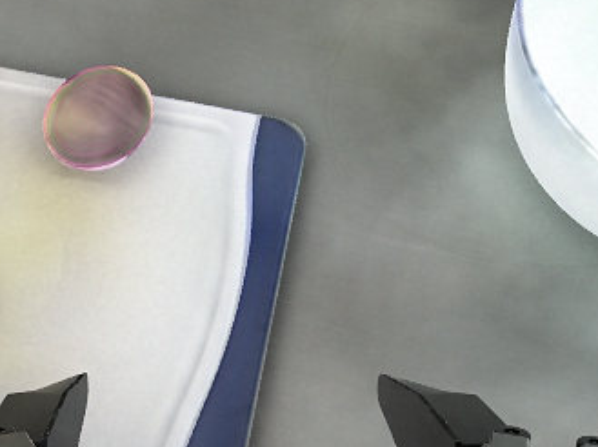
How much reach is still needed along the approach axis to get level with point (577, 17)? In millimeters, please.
approx. 221 mm
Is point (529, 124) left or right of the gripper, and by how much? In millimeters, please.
right: 131 mm
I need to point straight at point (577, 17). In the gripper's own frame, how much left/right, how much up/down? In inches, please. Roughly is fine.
right: 7 in / up: 5 in
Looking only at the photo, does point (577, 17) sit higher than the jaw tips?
yes
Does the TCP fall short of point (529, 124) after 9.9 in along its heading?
no
